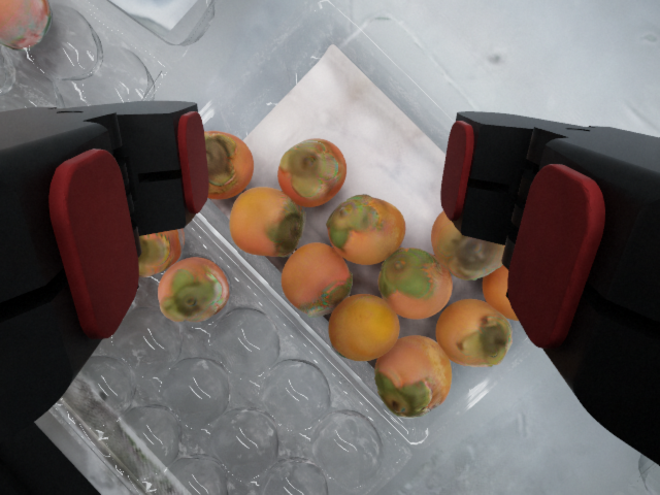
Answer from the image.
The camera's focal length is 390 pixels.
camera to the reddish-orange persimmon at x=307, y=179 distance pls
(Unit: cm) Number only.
21.2
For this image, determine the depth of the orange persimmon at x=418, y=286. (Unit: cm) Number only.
20.5
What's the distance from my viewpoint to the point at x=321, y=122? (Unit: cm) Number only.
25.2
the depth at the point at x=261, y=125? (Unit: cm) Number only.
25.5
